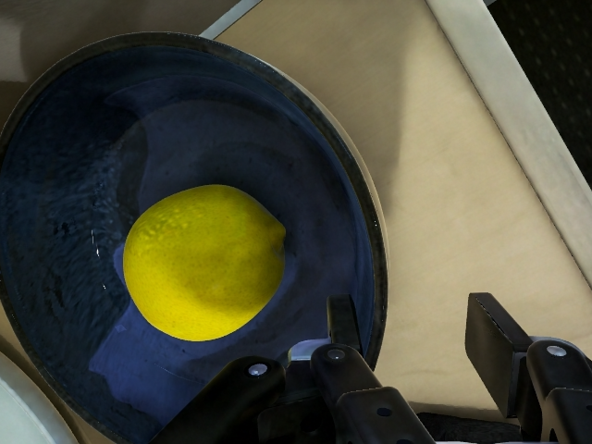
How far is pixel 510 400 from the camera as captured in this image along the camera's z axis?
0.435 ft

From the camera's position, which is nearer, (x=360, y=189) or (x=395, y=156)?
(x=360, y=189)

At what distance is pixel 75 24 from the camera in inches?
16.64

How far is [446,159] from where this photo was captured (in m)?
0.227

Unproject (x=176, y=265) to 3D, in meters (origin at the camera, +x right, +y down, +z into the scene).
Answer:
(-0.046, 0.017, 0.199)

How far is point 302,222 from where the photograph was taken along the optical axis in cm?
24.1

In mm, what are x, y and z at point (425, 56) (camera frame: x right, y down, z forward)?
(56, -71, 220)

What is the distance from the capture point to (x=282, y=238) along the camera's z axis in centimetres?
22.5

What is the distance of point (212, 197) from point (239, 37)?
0.082 meters

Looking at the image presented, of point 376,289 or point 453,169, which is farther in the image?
point 453,169

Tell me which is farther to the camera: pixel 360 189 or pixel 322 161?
pixel 322 161

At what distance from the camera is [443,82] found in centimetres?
22.0

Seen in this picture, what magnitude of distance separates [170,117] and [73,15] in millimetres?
234

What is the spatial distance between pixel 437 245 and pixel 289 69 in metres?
0.107

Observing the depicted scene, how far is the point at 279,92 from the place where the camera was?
18.0 centimetres

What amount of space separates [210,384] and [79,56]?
14.1 centimetres

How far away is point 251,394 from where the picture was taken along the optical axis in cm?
10.7
